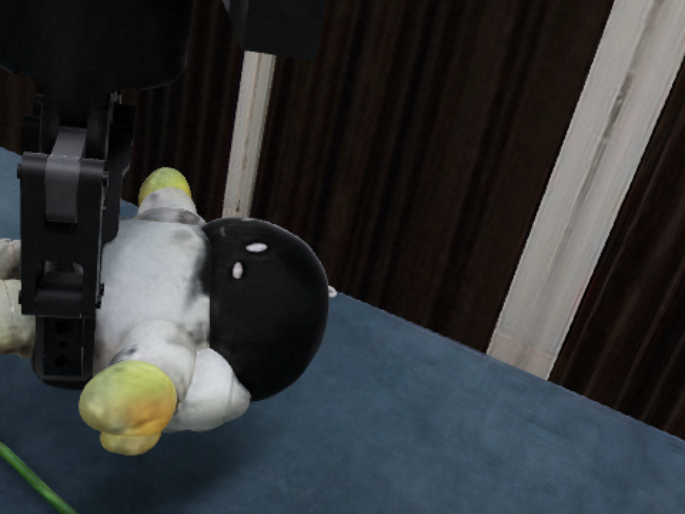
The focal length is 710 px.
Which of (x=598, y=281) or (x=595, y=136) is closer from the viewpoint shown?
(x=595, y=136)

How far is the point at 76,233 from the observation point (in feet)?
0.743

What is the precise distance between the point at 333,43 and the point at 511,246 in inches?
13.34

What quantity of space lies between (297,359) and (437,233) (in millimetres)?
450

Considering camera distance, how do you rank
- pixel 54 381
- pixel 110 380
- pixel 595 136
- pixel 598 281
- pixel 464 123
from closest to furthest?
pixel 110 380, pixel 54 381, pixel 595 136, pixel 598 281, pixel 464 123

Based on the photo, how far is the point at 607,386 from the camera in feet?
2.349

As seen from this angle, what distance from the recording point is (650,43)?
0.545 m

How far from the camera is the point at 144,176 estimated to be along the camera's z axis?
1.018 m

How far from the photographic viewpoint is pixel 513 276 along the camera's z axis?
0.670 metres

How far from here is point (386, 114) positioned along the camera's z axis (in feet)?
2.563

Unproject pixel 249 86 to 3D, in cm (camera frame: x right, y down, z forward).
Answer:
(-12.7, -23.1, 95.6)

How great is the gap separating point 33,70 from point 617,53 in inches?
18.25

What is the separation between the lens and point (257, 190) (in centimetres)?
101.1

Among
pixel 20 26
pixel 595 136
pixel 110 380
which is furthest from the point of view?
pixel 595 136

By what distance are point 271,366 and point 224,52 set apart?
729mm

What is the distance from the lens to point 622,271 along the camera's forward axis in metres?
0.641

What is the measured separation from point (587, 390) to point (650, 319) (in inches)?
3.65

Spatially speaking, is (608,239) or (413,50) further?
(413,50)

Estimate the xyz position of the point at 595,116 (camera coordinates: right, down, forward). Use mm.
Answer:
(204, -113, 579)

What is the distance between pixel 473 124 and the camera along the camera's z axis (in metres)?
0.684

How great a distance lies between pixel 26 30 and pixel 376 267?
2.045 feet

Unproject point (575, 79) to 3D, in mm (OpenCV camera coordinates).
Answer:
(191, -146, 591)

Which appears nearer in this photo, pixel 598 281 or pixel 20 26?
pixel 20 26
